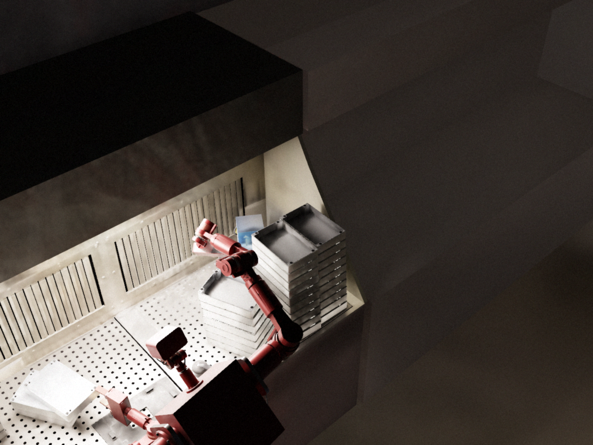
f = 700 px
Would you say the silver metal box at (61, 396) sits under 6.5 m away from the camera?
yes
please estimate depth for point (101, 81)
2.72 m
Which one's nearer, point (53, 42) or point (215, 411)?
point (215, 411)
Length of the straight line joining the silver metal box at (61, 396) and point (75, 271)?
0.51 m
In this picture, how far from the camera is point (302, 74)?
2.79 m
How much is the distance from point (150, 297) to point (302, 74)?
1.26 m
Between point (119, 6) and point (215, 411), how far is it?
1.85 m
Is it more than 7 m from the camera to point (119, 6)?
no
